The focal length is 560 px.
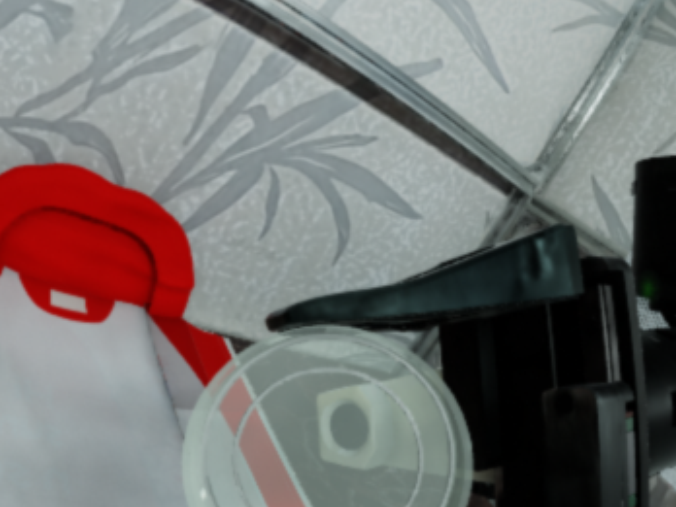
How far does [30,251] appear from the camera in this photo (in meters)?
0.518

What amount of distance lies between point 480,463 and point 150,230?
0.485 meters

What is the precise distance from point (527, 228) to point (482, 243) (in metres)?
0.077

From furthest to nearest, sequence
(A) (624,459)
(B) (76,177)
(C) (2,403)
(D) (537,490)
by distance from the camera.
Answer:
(B) (76,177)
(C) (2,403)
(D) (537,490)
(A) (624,459)

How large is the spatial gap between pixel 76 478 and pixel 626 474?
35.9cm

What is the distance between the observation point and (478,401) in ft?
0.571

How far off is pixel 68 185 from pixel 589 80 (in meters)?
0.762

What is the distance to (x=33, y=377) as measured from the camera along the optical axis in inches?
16.14

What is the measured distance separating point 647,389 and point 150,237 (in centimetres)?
52.4

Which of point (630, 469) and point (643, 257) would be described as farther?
point (643, 257)

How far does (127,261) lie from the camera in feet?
1.906

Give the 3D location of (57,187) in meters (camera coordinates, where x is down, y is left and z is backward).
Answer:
(-0.068, 0.278, -0.502)

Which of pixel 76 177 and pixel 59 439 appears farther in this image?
pixel 76 177

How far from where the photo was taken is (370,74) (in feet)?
1.982

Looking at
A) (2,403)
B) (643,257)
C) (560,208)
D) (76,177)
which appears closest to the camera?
(643,257)

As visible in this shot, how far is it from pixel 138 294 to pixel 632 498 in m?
0.566

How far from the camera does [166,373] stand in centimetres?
52.0

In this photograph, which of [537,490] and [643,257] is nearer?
[537,490]

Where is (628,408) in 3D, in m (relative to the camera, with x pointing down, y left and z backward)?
(0.045, -0.086, -0.144)

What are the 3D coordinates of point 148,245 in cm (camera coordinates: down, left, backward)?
(-0.9, 20.5, -58.0)

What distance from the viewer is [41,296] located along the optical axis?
51.4 centimetres

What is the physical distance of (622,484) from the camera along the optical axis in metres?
0.131

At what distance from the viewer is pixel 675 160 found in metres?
0.188
